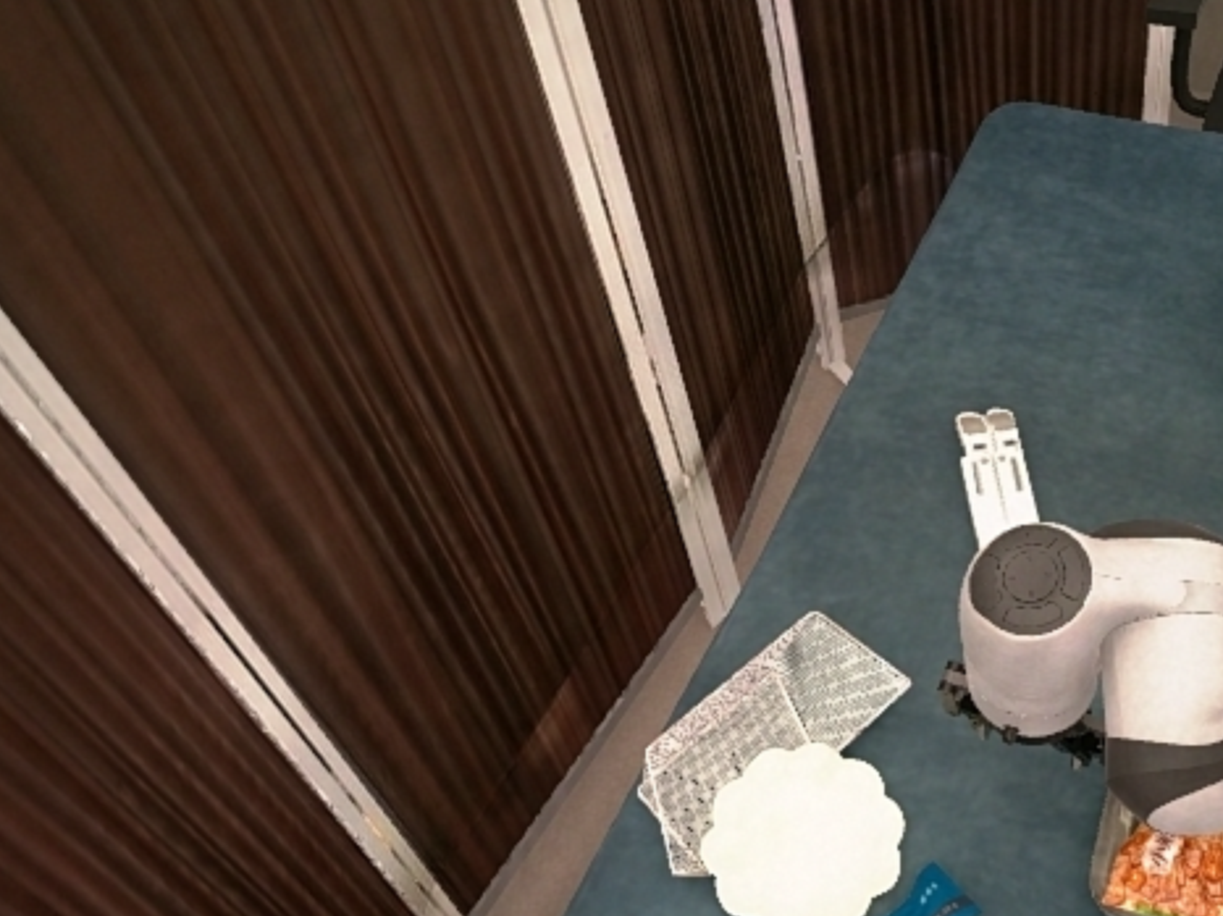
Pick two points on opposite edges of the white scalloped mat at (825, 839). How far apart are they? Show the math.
True size ~ 16.7 cm
Opposite edges: (704, 839), (899, 839)
Size in pixels = 899 - 704 = 195 px
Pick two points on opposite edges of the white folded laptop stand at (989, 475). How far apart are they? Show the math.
True size ~ 6.4 cm
Opposite edges: (963, 482), (1025, 468)
Size in pixels = sqrt((1025 - 963)**2 + (482 - 468)**2) = 64 px
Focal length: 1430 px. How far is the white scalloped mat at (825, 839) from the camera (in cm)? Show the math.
Depth = focal length * true size / size in pixels = 1430 * 16.7 / 195 = 122.5 cm
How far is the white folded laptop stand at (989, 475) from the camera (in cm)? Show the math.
Depth = focal length * true size / size in pixels = 1430 * 6.4 / 64 = 143.0 cm
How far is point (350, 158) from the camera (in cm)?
128.3
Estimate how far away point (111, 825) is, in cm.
109.8
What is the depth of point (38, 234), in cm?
104.1
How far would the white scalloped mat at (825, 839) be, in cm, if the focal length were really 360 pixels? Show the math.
Depth = focal length * true size / size in pixels = 360 * 16.7 / 195 = 30.8 cm
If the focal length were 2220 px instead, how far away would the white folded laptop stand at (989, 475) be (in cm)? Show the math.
Depth = focal length * true size / size in pixels = 2220 * 6.4 / 64 = 222.0 cm
